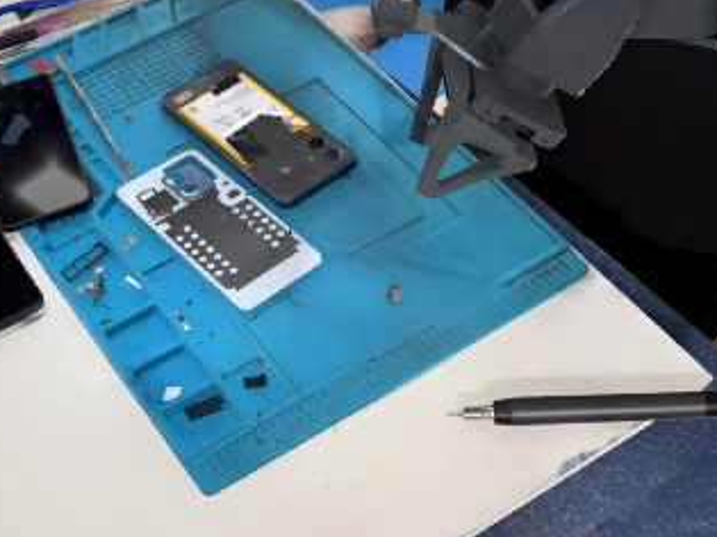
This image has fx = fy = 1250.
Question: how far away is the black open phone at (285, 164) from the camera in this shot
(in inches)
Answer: Approximately 36.7in

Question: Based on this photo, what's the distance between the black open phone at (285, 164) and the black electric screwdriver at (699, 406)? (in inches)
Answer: Approximately 13.7in

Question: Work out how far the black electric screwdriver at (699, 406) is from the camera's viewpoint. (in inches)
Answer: Approximately 30.2in

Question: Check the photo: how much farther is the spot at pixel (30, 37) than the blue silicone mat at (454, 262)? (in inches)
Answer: Approximately 7.7in

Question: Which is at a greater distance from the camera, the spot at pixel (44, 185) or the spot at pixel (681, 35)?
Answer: The spot at pixel (44, 185)

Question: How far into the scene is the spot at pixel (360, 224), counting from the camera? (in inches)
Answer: Approximately 35.5in

